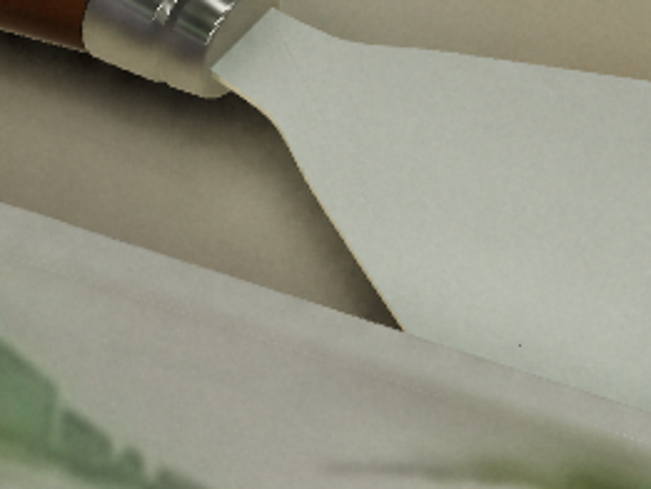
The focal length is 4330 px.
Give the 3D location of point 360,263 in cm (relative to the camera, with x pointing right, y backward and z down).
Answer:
(0.3, -39.0, 0.2)

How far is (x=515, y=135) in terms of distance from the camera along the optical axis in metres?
0.40

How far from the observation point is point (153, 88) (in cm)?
41.7

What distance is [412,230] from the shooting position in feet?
1.29

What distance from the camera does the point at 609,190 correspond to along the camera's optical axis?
398 mm

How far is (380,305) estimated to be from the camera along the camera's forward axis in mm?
398

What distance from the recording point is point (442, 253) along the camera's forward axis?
0.39 metres

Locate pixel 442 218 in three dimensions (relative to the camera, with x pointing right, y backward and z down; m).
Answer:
(0.011, -0.394, -0.002)

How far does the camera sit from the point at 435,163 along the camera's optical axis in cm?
39.8

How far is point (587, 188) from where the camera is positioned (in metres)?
0.40

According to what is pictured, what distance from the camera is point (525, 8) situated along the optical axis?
425mm
